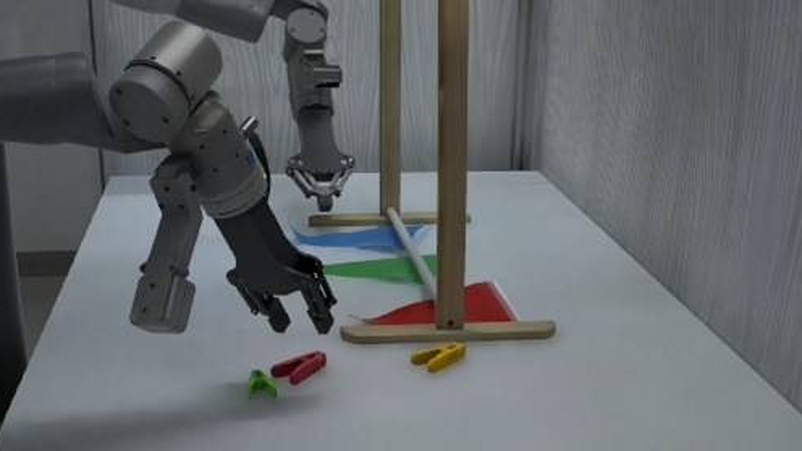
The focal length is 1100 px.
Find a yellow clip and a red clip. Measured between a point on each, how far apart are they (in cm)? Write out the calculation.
Yellow clip: at (435, 364), depth: about 105.2 cm
Red clip: at (301, 362), depth: about 104.2 cm
Gap in the image plane: about 12.7 cm
Depth gap = 105.2 - 104.2 = 1.0 cm
Total distance = sqrt(gap in the image plane^2 + depth gap^2) = sqrt(12.7^2 + 1.0^2) = 12.7 cm
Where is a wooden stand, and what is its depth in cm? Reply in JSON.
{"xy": [453, 159], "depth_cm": 107.7}
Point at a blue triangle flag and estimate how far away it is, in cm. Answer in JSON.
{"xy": [340, 241], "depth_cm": 144.3}
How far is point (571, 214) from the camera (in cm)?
159.7
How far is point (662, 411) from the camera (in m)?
0.988
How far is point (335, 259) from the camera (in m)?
1.376
